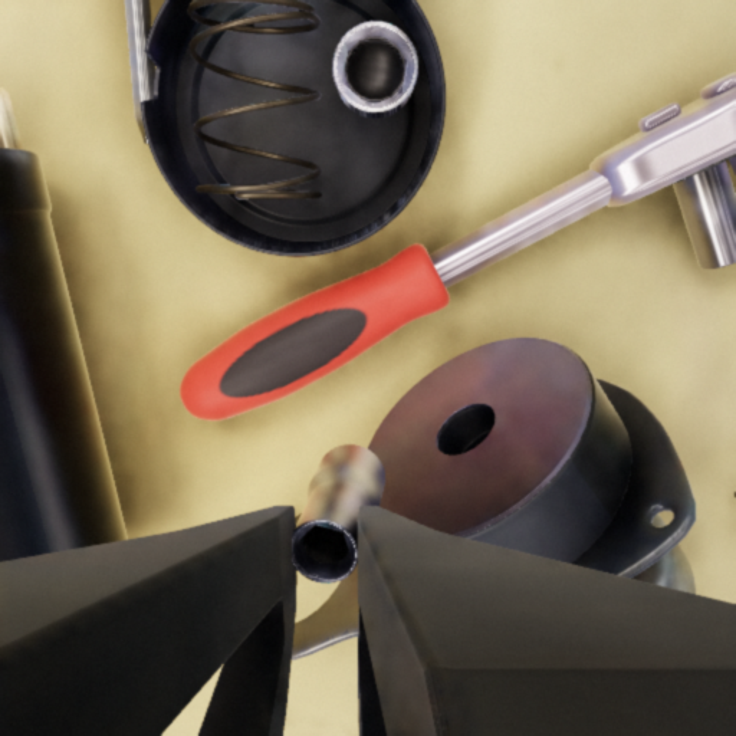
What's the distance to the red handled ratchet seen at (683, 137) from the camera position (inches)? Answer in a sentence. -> Relative to the camera, the red handled ratchet seen at (683, 137) sits at a depth of 6.0 in.
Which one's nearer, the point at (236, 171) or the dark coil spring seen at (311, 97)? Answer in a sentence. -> In the depth comparison of the point at (236, 171) and the dark coil spring seen at (311, 97), the closer one is the dark coil spring seen at (311, 97).
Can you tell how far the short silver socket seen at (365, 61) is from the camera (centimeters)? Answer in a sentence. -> From the lens, the short silver socket seen at (365, 61) is about 15.2 cm away.
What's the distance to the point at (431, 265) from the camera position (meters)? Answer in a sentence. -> The camera sees the point at (431, 265) at a depth of 0.164 m.
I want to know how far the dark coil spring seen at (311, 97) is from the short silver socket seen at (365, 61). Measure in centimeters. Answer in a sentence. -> The short silver socket seen at (365, 61) lies at a distance from the dark coil spring seen at (311, 97) of about 1.4 cm.
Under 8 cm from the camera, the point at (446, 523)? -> No
